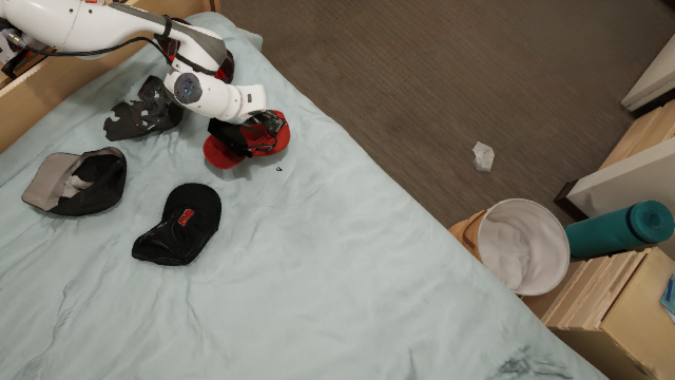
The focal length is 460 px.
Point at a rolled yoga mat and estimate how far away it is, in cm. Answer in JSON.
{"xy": [630, 221], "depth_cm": 182.3}
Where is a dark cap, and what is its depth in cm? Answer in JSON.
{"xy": [182, 229], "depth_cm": 128.4}
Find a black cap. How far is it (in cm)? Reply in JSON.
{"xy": [69, 187], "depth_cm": 126.0}
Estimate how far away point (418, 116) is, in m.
2.418
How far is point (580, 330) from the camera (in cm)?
163.8
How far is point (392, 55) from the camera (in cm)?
249.6
